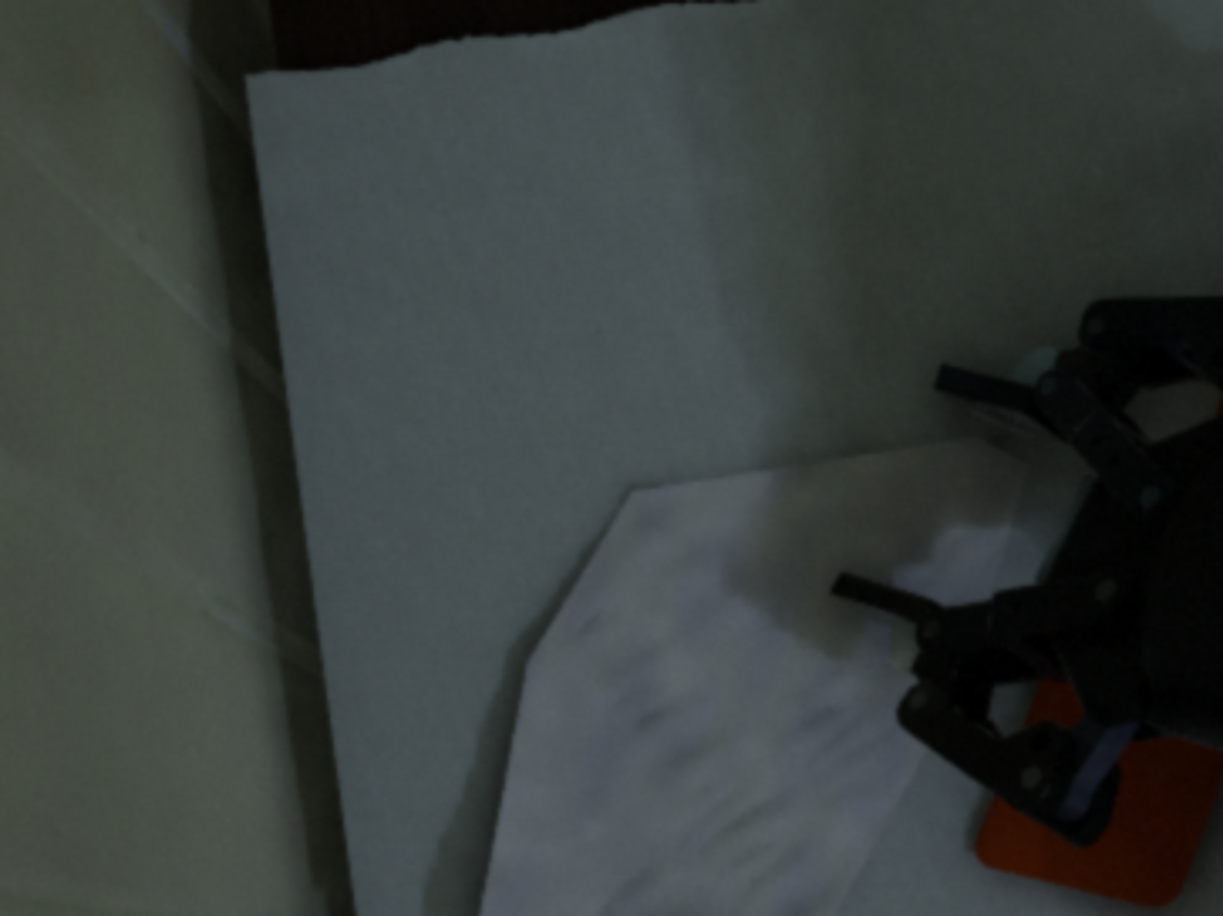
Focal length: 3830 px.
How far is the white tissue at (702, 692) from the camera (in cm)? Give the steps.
Physical size ≈ 10.5 cm
Edge pixels: (549, 628), (909, 780)
Size in pixels = √((909 − 549)² + (780 − 628)²) = 391 px
Distance = focal length × physical size / size in pixels = 3830 × 10.5 / 391 = 102.9 cm
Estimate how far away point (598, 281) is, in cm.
104.3
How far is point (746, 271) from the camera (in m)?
1.042
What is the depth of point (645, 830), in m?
1.025
